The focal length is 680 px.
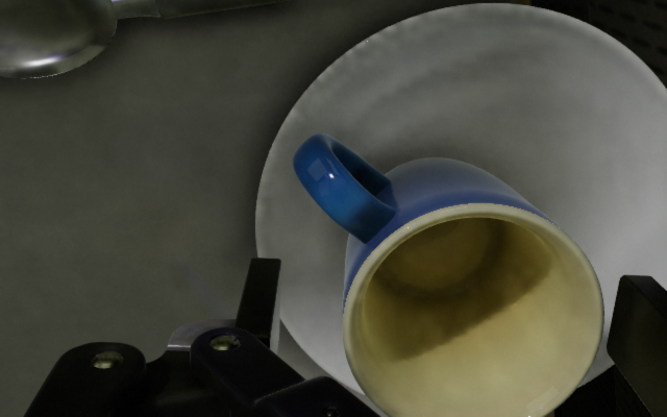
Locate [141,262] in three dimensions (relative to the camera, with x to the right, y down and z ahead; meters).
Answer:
(-0.067, 0.019, 0.238)

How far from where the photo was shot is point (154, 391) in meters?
0.111

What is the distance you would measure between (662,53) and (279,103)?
0.163m

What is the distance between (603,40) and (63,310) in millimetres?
201

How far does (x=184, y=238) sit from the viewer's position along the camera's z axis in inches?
9.25

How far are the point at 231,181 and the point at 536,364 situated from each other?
112 mm

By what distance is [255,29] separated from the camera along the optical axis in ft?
0.694

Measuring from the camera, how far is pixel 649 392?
0.144 metres

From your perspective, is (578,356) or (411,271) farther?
(411,271)

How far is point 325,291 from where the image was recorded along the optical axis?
0.758 ft

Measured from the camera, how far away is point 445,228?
0.706 ft

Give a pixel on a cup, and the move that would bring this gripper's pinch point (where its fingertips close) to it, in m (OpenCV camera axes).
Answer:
[483,293], offset (0.020, 0.008, 0.043)

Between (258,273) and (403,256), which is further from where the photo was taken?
(403,256)

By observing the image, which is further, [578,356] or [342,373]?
[342,373]

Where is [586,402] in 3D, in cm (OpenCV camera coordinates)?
(21.9, 16.8, 58.9)

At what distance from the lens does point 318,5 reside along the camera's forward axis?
0.209 meters

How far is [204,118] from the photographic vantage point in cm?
22.1

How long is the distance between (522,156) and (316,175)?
89mm
